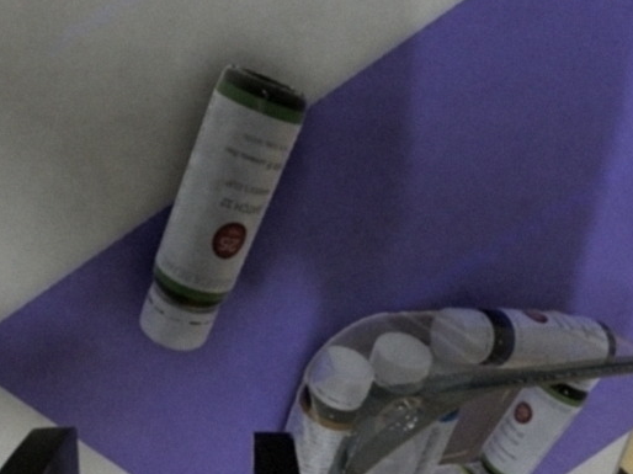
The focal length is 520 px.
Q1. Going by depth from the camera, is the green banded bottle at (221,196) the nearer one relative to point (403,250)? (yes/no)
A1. Yes.

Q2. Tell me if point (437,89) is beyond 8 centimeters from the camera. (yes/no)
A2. Yes.

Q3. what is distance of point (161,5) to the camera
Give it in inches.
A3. 4.9 inches.

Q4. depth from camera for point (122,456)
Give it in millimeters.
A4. 188 millimeters.

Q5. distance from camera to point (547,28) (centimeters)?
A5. 17.7 centimeters.

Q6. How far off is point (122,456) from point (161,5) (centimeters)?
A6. 15.9 centimeters.

